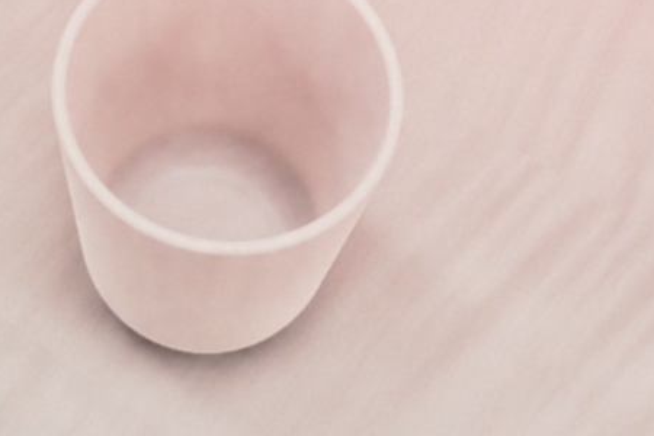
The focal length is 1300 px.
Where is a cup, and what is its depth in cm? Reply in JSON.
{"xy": [205, 108], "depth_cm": 35.7}
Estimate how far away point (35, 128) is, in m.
0.382
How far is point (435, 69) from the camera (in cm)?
39.5
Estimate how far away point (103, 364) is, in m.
0.363
